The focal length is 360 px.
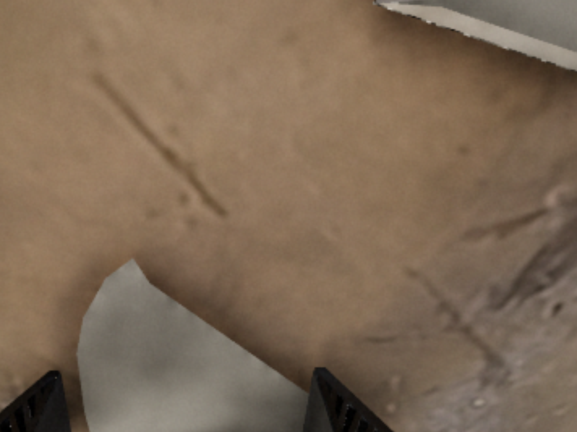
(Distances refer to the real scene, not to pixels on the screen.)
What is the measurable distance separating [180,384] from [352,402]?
0.04 meters

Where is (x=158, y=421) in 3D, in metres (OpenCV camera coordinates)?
(-0.040, 0.055, 0.103)

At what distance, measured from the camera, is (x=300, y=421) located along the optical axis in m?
0.12

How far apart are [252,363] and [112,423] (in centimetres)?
4.2

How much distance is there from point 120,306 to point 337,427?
55mm

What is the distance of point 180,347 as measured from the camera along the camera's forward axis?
0.09m

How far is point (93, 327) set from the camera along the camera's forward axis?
3.21 inches

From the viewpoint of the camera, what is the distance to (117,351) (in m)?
0.09

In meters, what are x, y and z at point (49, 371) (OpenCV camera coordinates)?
(-0.064, 0.040, 0.087)

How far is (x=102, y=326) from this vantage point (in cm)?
8.2

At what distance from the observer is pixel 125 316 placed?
0.271 ft

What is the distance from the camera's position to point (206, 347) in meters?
0.09

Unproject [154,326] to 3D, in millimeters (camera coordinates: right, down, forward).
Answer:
(-36, 26, 86)

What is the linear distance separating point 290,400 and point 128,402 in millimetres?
43

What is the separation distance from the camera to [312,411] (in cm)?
10.7

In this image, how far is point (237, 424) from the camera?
0.366ft
